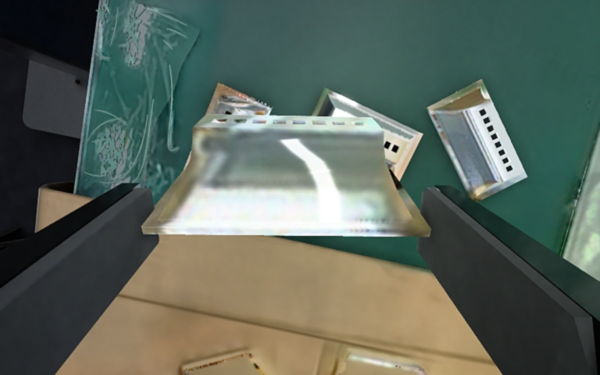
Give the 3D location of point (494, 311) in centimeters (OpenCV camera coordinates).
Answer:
(2.9, 1.8, 4.7)

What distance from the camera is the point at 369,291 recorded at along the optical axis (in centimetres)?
18.9

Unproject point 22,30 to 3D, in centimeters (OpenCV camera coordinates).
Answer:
(-44.1, -24.9, 50.1)

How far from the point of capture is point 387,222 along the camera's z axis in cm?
7.0

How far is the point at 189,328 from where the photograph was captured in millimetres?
194

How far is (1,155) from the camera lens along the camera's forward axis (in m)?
0.942

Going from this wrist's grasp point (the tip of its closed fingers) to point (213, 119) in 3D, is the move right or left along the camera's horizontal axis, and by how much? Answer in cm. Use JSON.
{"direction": "left", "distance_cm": 1.8}

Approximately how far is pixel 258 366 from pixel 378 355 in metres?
0.074

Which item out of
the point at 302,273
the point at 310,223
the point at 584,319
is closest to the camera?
the point at 584,319

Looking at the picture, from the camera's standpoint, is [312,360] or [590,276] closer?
[590,276]

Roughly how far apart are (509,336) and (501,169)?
148 millimetres

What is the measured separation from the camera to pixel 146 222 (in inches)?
2.69

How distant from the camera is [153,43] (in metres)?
0.182

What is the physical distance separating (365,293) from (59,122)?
102.8 centimetres

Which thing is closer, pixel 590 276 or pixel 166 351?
pixel 590 276

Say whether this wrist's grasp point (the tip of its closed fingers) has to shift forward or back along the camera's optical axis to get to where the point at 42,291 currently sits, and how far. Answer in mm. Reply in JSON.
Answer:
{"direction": "back", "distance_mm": 34}

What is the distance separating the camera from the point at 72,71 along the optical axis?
729 mm

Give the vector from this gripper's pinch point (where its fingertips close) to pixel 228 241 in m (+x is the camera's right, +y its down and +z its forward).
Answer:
(-0.040, 0.026, 0.113)

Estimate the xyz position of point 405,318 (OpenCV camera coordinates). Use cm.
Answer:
(6.3, 7.9, 19.0)

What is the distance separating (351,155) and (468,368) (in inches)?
7.53

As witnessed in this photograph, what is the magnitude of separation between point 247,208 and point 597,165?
8.64 inches

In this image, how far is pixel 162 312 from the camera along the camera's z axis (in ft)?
0.634

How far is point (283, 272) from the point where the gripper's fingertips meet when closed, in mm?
123

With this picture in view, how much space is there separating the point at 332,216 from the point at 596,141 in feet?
0.668

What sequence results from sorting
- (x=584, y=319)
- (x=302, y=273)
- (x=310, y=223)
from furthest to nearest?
1. (x=302, y=273)
2. (x=310, y=223)
3. (x=584, y=319)

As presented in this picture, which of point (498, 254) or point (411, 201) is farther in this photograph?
point (411, 201)

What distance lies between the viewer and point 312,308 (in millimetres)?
191
